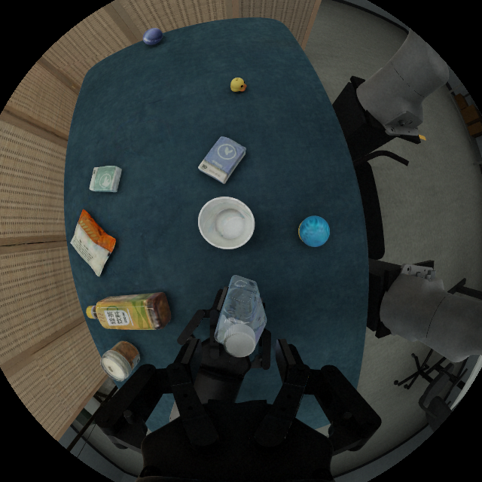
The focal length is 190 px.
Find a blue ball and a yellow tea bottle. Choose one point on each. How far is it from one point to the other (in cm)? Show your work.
Blue ball: at (319, 232), depth: about 26.7 cm
Yellow tea bottle: at (151, 313), depth: about 27.4 cm
Gap in the image plane: about 30.1 cm
Depth gap = 27.4 - 26.7 = 0.7 cm
Straight-line distance = sqrt(gap in the image plane^2 + depth gap^2) = sqrt(30.1^2 + 0.7^2) = 30.1 cm
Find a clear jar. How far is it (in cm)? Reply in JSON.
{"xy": [126, 349], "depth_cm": 30.9}
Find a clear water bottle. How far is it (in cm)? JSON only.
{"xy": [239, 297], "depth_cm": 21.1}
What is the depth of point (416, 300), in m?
0.236
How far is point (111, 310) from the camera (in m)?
0.275
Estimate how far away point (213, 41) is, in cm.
30.2
